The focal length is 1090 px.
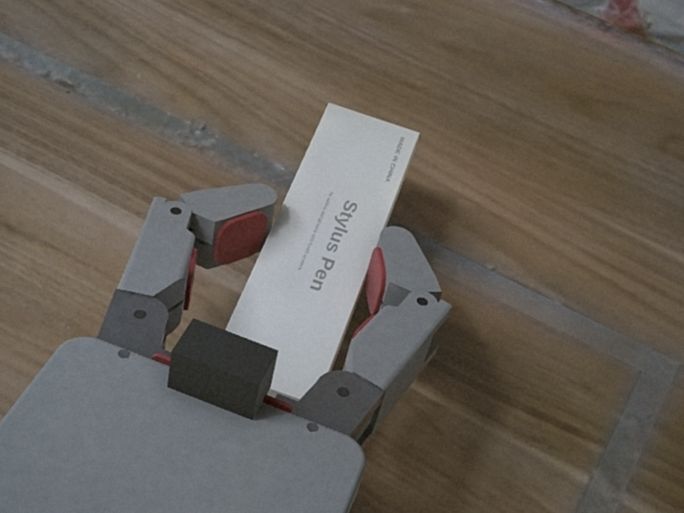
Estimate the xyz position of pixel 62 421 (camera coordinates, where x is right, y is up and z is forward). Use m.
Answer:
(-0.115, -0.068, 0.448)

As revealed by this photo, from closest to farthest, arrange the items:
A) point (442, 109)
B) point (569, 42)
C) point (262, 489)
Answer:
1. point (262, 489)
2. point (442, 109)
3. point (569, 42)

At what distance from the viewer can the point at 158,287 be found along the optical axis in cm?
51.8

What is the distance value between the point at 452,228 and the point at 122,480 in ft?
1.066

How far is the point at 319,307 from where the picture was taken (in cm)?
57.3

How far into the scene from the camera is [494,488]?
595 mm

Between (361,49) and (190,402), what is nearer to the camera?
(190,402)

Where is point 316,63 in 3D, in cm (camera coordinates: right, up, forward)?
(-1.8, 13.6, 77.1)

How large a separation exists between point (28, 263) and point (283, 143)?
184mm

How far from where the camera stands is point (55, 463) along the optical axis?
0.433m

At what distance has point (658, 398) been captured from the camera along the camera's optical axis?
2.086 feet

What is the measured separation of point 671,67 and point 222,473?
510 mm

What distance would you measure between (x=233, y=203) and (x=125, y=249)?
4.72 inches

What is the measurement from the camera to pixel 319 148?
0.631 metres

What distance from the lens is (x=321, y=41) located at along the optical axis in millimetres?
784

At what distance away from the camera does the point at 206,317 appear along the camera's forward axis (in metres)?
0.644

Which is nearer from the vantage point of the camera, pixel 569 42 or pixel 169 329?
pixel 169 329

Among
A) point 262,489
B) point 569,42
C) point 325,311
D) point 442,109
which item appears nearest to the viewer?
point 262,489

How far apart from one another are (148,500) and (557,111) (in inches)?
17.69

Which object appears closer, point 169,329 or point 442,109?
point 169,329

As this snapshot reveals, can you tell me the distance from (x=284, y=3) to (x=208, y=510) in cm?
47.1

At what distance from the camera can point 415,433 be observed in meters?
0.611

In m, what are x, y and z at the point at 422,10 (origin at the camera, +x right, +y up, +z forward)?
(0.060, 0.184, 0.811)
